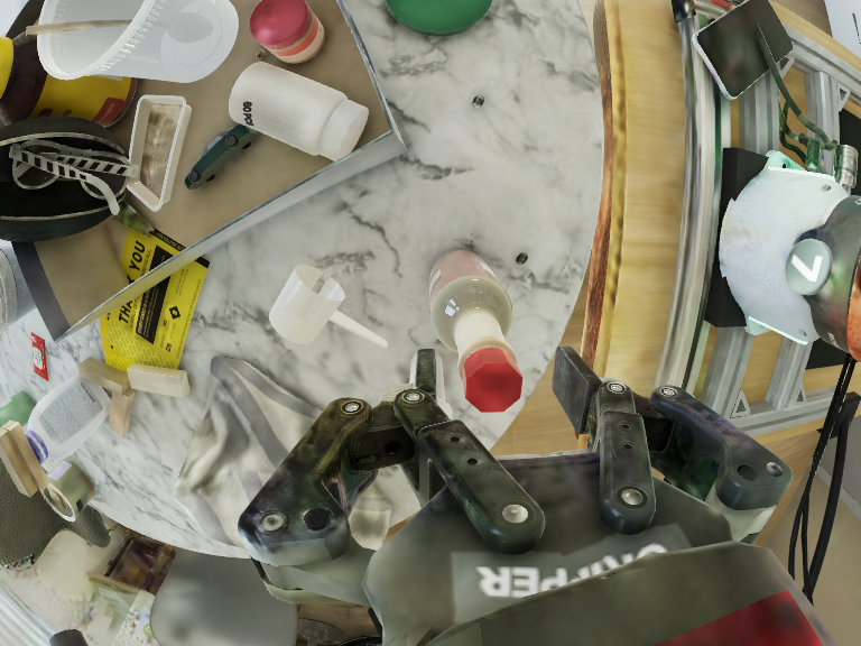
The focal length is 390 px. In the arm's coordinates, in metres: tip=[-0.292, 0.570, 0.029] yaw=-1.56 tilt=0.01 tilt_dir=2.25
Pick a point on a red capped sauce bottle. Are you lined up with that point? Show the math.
Red capped sauce bottle: pixel (481, 301)
Going straight down, the gripper lands at: (474, 310)
Error right in the image ≈ 0.001 m
Error up in the image ≈ 0.012 m
Image right, in the arm's axes = (cos(yaw), sin(yaw)) = (cos(-1.56), sin(-1.56)) = (0.011, -1.000)
Image up, in the arm's axes = (-sin(yaw), cos(yaw)) = (1.000, 0.011)
Move = error right * image right + error up * image up = 0.001 * (0.011, -1.000) + 0.012 * (1.000, 0.011) = (0.012, -0.001) m
Target = tip + move = (-0.292, 0.570) + (0.012, -0.001) = (-0.280, 0.569) m
Distance to move = sqrt(0.012^2 + (-0.001)^2) = 0.012 m
Lined up (within 0.02 m)? 0.012 < 0.02, so yes
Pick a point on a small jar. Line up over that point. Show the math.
Small jar: pixel (297, 20)
Going straight down, the gripper lands at: (474, 310)
Error right in the image ≈ -0.114 m
Error up in the image ≈ 0.196 m
Image right, in the arm's axes = (cos(yaw), sin(yaw)) = (cos(-1.56), sin(-1.56)) = (0.011, -1.000)
Image up, in the arm's axes = (-sin(yaw), cos(yaw)) = (1.000, 0.011)
Move = error right * image right + error up * image up = -0.114 * (0.011, -1.000) + 0.196 * (1.000, 0.011) = (0.195, 0.116) m
Target = tip + move = (-0.292, 0.570) + (0.195, 0.116) = (-0.097, 0.686) m
Distance to move = sqrt(0.195^2 + 0.116^2) = 0.227 m
Lined up already (within 0.02 m)? 0.227 >= 0.02, so no
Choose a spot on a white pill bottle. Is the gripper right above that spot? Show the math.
White pill bottle: pixel (293, 94)
Going straight down, the gripper lands at: (474, 310)
Error right in the image ≈ -0.117 m
Error up in the image ≈ 0.142 m
Image right, in the arm's axes = (cos(yaw), sin(yaw)) = (cos(-1.56), sin(-1.56)) = (0.011, -1.000)
Image up, in the arm's axes = (-sin(yaw), cos(yaw)) = (1.000, 0.011)
Move = error right * image right + error up * image up = -0.117 * (0.011, -1.000) + 0.142 * (1.000, 0.011) = (0.141, 0.119) m
Target = tip + move = (-0.292, 0.570) + (0.141, 0.119) = (-0.151, 0.689) m
Distance to move = sqrt(0.141^2 + 0.119^2) = 0.185 m
Lined up (within 0.02 m)? 0.185 >= 0.02, so no
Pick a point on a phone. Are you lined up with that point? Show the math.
Phone: pixel (730, 37)
Going straight down, the gripper lands at: (474, 310)
Error right in the image ≈ 0.255 m
Error up in the image ≈ 0.247 m
Image right, in the arm's axes = (cos(yaw), sin(yaw)) = (cos(-1.56), sin(-1.56)) = (0.011, -1.000)
Image up, in the arm's axes = (-sin(yaw), cos(yaw)) = (1.000, 0.011)
Move = error right * image right + error up * image up = 0.255 * (0.011, -1.000) + 0.247 * (1.000, 0.011) = (0.250, -0.252) m
Target = tip + move = (-0.292, 0.570) + (0.250, -0.252) = (-0.042, 0.318) m
Distance to move = sqrt(0.250^2 + (-0.252)^2) = 0.355 m
Lined up (within 0.02 m)? 0.355 >= 0.02, so no
